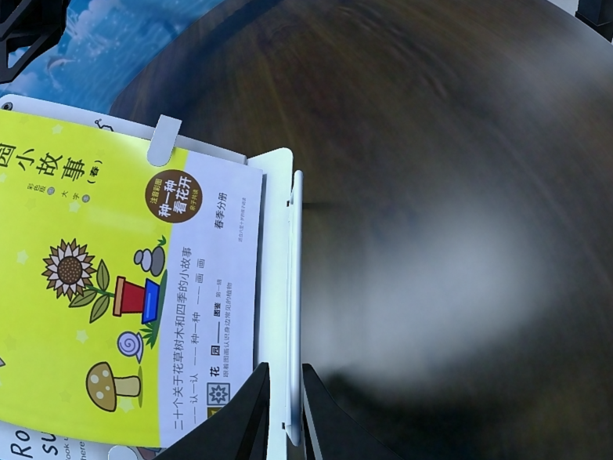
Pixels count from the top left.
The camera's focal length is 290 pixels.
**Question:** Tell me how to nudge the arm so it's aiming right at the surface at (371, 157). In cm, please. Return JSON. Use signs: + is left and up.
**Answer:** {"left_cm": -4.7, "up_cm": 7.6}

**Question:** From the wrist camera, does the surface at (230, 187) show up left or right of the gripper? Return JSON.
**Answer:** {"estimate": "left"}

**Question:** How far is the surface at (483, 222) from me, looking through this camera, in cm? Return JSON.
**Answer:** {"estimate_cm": 11.8}

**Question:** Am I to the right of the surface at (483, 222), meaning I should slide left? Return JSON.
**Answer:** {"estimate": false}

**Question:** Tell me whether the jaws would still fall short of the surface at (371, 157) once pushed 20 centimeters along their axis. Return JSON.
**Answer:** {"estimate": false}

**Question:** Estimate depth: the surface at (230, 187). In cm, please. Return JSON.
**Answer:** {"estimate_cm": 16.3}

